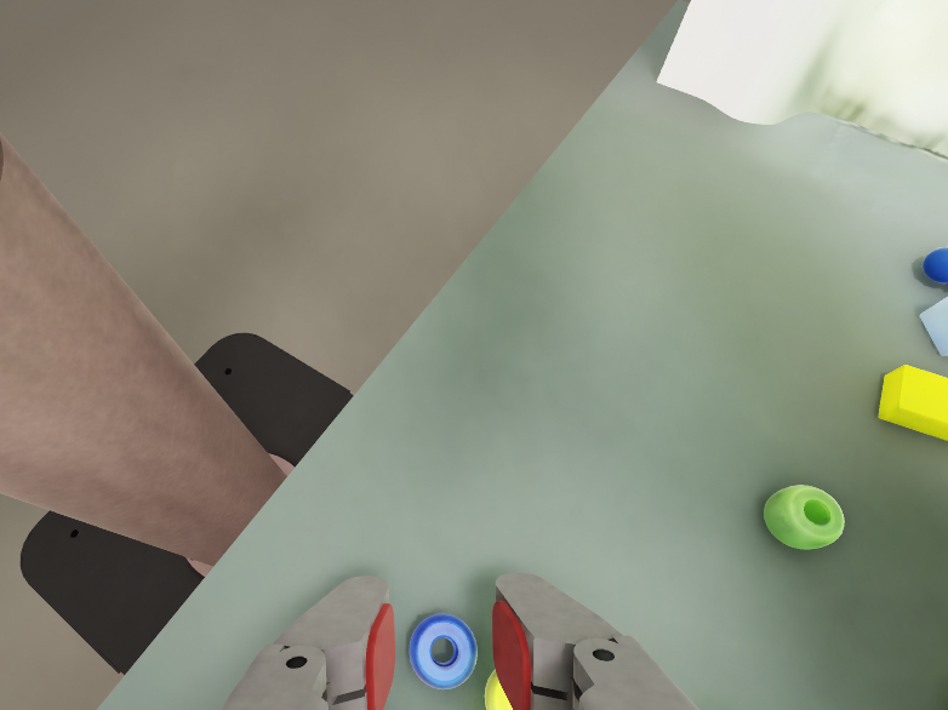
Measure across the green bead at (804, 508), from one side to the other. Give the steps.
Actual size ≈ 2.8 cm
Edges: (804, 486), (804, 548)
Size in the image = 548 - 486 = 62 px
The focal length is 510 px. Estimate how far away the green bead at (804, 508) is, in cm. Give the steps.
Depth = focal length * actual size / size in the image = 510 * 2.8 / 62 = 23.0 cm
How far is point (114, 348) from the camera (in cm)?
29.4
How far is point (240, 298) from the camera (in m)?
1.209
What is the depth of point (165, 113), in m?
1.491
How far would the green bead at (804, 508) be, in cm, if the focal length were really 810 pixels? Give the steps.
Depth = focal length * actual size / size in the image = 810 * 2.8 / 62 = 36.6 cm
